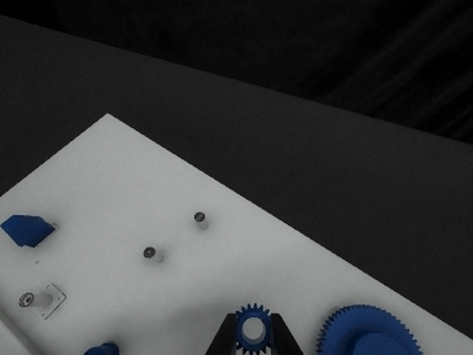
As viewed from the wrist camera, by how much is the small blue block at [39, 228] above or below the gripper's line?
0.008 m up
Tell me how far into the scene the small blue block at [39, 228] sits, measured from the camera.
[A] 0.164 m [B] 0.311 m
[A] 0.164 m
Is the gripper to the left of the small blue block at [39, 228] in the image?
[A] No [B] Yes
[A] No
